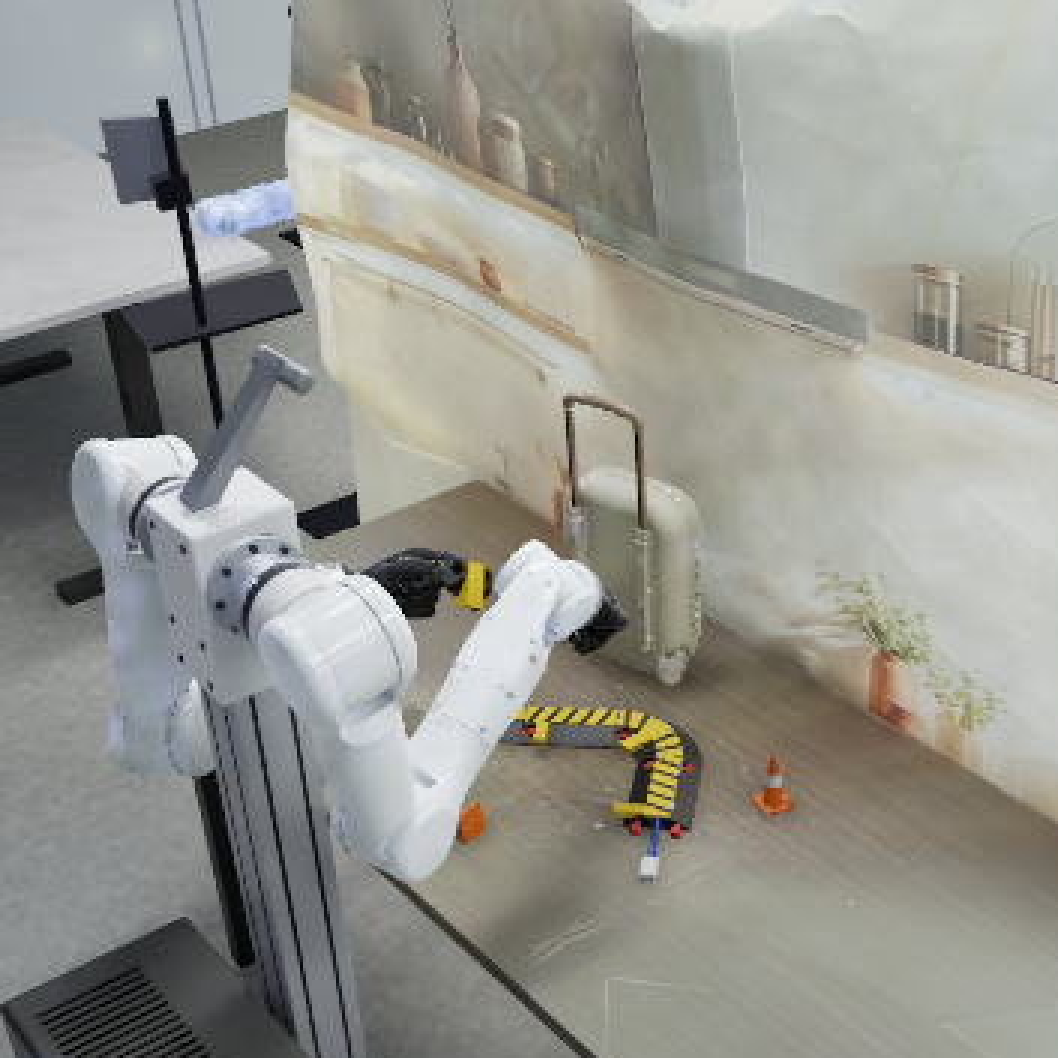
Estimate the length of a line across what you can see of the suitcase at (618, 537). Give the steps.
Physical size: about 19.1 cm
Opposite edges: (567, 537), (700, 537)
Apparent size = 700 - 567 = 133 px
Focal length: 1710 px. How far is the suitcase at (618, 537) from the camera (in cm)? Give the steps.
Distance from the camera = focal length * physical size / apparent size = 1710 * 19.1 / 133 = 245.6 cm
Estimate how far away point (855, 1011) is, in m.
1.910
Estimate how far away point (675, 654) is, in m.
2.418
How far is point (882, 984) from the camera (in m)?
1.942
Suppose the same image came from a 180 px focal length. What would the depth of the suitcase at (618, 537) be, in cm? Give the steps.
Distance from the camera = focal length * physical size / apparent size = 180 * 19.1 / 133 = 25.8 cm
